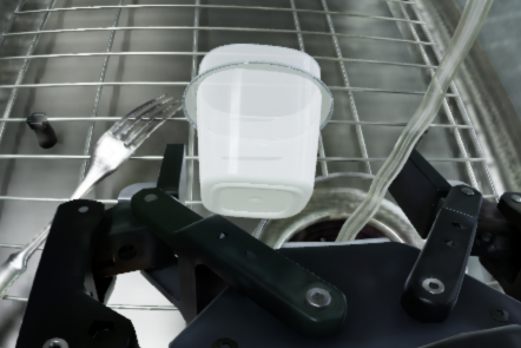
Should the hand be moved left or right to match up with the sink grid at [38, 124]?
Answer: Left
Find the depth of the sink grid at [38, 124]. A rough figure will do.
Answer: 23 centimeters
